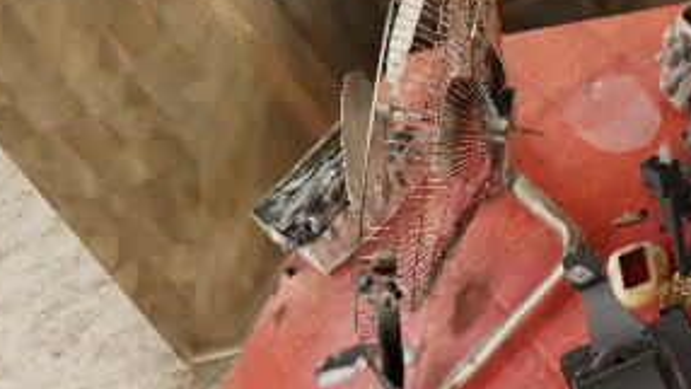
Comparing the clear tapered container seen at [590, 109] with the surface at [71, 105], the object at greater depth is the surface at [71, 105].
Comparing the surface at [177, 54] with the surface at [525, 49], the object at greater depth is the surface at [177, 54].
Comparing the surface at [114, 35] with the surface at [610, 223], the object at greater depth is the surface at [114, 35].
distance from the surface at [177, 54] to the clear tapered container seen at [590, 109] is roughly 3.0 ft
